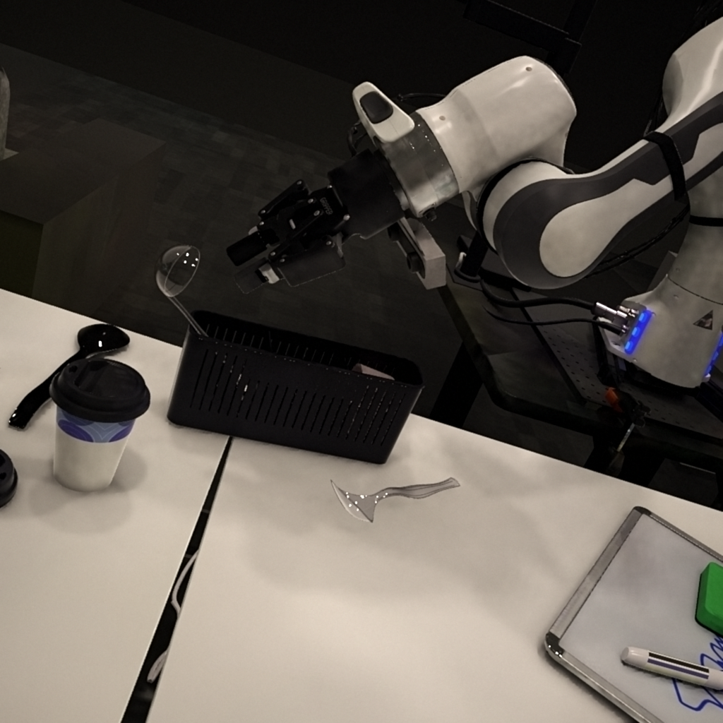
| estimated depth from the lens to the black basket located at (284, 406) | 822 millimeters |
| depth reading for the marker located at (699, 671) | 718 millimeters |
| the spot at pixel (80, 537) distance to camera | 638 millimeters |
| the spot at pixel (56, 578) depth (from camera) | 594 millimeters |
